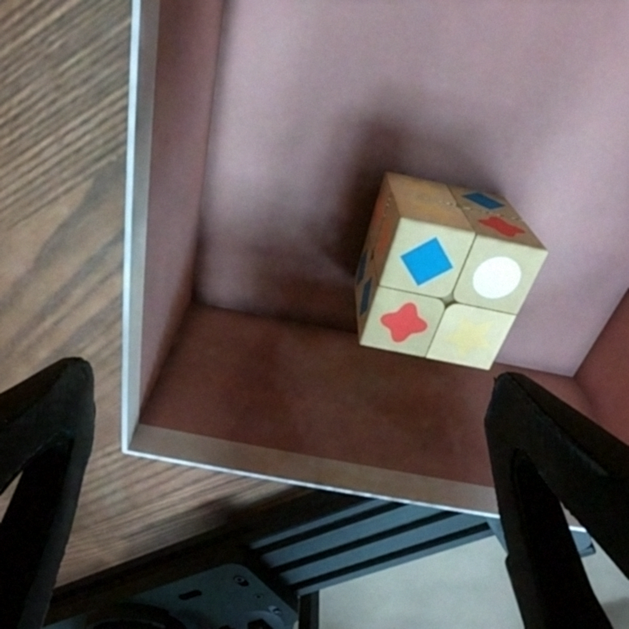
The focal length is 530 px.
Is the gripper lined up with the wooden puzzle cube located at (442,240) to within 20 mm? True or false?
False.
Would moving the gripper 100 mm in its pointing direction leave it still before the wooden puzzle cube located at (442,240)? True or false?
False.
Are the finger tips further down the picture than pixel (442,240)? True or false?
True.
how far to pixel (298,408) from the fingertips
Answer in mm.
98
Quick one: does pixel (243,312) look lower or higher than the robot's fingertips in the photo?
Higher.
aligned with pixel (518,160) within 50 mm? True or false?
False.
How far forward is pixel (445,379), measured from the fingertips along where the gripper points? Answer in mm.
97
